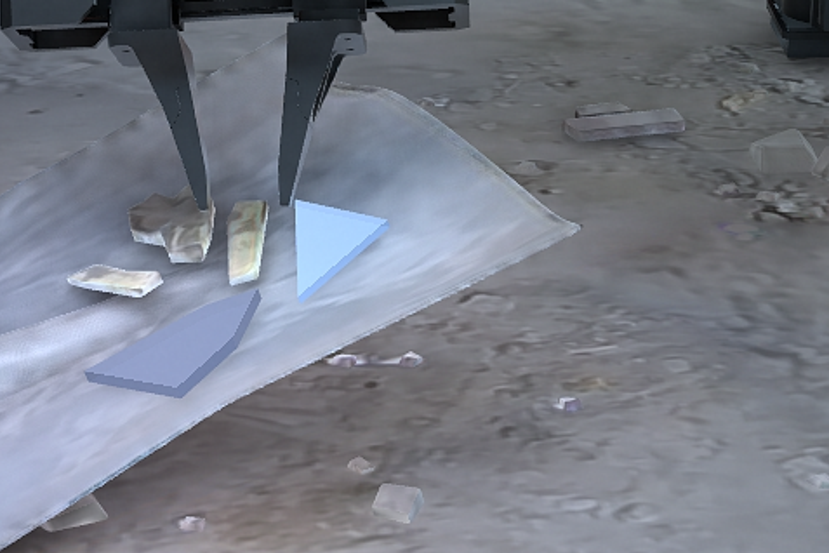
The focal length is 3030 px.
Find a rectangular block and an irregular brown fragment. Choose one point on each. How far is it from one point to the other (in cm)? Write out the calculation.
Rectangular block: at (642, 124), depth ≈ 152.5 cm
Irregular brown fragment: at (192, 244), depth ≈ 122.5 cm
Difference across the image ≈ 23.8 cm
Depth difference = 152.5 - 122.5 = 30.0 cm
Total distance = √(difference across the image² + depth difference²) = √(23.8² + 30.0²) = 38.3 cm
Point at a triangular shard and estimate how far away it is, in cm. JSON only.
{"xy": [332, 230], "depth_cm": 121.5}
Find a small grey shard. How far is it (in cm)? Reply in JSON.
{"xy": [218, 338], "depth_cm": 116.8}
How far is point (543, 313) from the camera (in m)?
1.319
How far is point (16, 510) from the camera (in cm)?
112.7
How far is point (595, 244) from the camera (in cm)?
139.3
